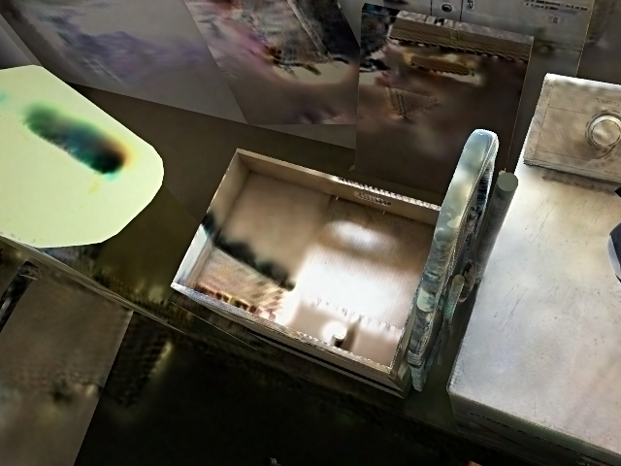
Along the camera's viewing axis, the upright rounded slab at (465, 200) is 2.4ft out.
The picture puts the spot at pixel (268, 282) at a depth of 4.3ft.
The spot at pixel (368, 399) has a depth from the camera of 6.8ft.
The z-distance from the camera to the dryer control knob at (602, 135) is 3.7ft.
